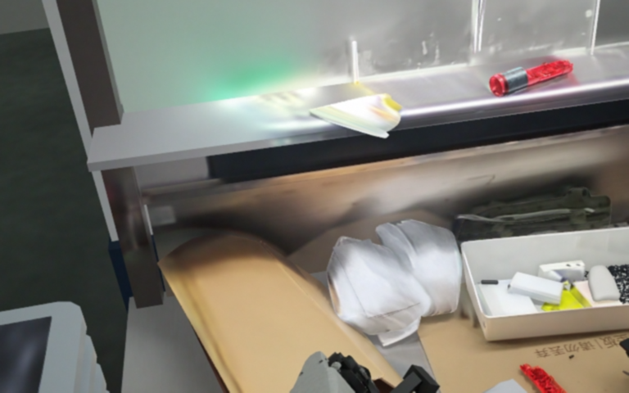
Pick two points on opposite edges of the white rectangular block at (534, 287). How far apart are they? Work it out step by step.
Real size: about 9.8 cm
Opposite edges: (510, 281), (561, 294)
Apparent size = sqrt((561 - 510)^2 + (294 - 281)^2) = 53 px
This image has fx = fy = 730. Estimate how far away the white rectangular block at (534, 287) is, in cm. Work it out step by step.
Distance = focal length * real size / apparent size = 730 * 9.8 / 53 = 135.0 cm
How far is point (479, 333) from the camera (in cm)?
136.0
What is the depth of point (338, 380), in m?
0.83
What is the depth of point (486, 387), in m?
1.25
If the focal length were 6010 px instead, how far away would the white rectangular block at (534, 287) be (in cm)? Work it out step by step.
Distance = focal length * real size / apparent size = 6010 * 9.8 / 53 = 1111.3 cm
